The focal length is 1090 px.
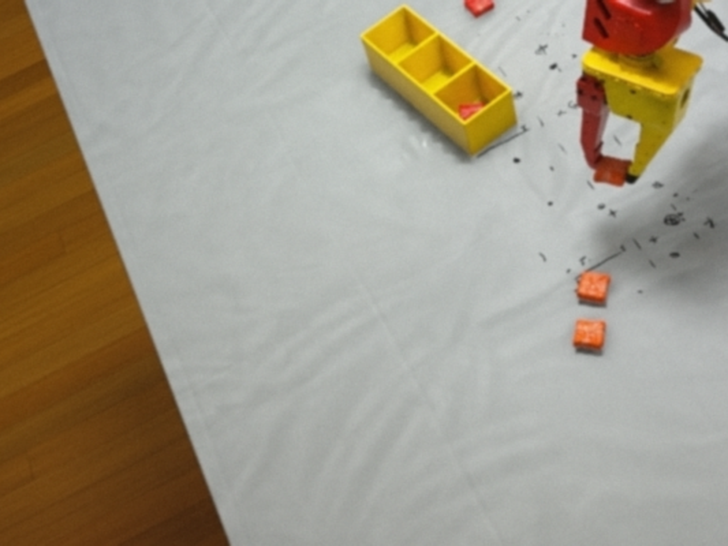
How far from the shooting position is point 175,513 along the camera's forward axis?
160.6cm

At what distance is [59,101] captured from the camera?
2156mm

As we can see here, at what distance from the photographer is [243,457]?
774 millimetres

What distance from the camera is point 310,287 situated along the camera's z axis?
0.840 meters

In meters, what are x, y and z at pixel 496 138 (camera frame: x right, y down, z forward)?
(0.107, -0.108, 0.875)

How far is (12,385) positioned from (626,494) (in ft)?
4.395

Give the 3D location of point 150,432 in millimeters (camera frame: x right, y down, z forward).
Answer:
(-330, 247, 1692)

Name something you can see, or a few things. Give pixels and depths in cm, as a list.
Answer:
- orange candy (613, 175): 75.6 cm
- yellow box (428, 62): 91.2 cm

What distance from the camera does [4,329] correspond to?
6.146 feet

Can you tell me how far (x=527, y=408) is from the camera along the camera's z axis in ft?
2.434

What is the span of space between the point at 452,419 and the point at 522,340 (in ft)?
0.252

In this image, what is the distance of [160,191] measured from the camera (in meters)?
0.931

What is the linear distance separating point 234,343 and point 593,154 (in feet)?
0.988

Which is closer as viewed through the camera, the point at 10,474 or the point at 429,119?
the point at 429,119

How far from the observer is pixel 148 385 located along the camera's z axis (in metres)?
1.741

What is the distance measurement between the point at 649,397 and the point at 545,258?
0.443ft

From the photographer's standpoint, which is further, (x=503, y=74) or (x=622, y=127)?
(x=503, y=74)
